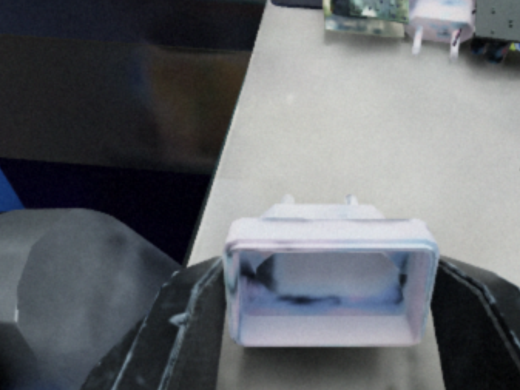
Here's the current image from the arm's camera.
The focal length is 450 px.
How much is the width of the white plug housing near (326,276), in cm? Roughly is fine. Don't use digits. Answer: four centimetres
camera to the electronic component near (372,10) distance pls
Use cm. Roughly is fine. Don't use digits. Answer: twenty-one centimetres
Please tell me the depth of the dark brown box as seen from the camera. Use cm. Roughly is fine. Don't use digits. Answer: fifty-seven centimetres
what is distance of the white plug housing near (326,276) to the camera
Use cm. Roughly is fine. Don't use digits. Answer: eleven centimetres
